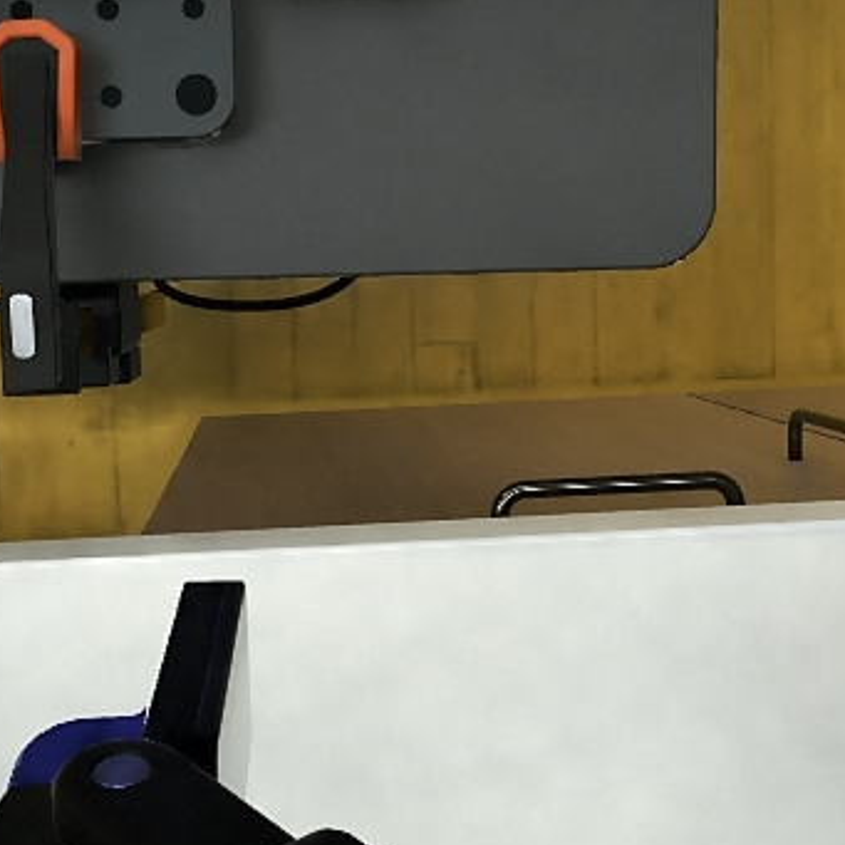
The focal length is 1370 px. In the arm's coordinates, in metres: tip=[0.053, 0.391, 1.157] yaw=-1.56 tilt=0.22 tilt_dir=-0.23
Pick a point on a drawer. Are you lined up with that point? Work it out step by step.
Drawer: at (675, 484)
Where the gripper would land: (319, 316)
Offset right in the image ≈ 0.127 m
Offset up in the image ≈ -0.049 m
Image right, in the arm's axes = (cos(yaw), sin(yaw)) = (cos(-1.56), sin(-1.56)) = (0.011, -1.000)
Image up, in the arm's axes = (-sin(yaw), cos(yaw)) = (1.000, 0.011)
Move = offset right · image right + offset up · image up = 0.127 · (0.011, -1.000) + (-0.049) · (1.000, 0.011) = (-0.048, -0.128) m
Target = tip + move = (0.053, 0.391) + (-0.048, -0.128) = (0.005, 0.263) m
Length of the move = √((-0.048)² + (-0.128)²) = 0.137 m
Lined up (within 0.02 m)? 0.137 ≥ 0.02, so no
